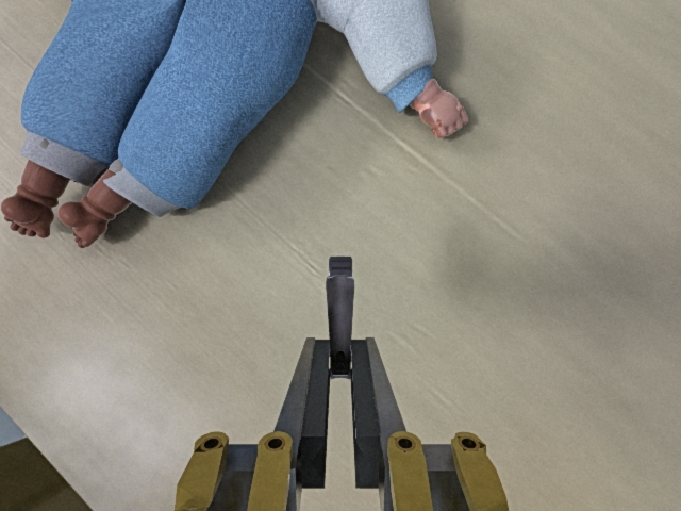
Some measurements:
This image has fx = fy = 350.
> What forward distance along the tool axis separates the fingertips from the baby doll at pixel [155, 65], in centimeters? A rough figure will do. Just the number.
16
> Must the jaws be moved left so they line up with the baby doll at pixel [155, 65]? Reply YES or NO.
YES
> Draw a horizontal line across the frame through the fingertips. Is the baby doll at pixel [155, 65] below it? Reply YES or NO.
NO
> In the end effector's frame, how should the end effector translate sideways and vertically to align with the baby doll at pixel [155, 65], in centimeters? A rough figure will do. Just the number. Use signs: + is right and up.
-16, 18
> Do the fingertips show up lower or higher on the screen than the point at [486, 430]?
higher
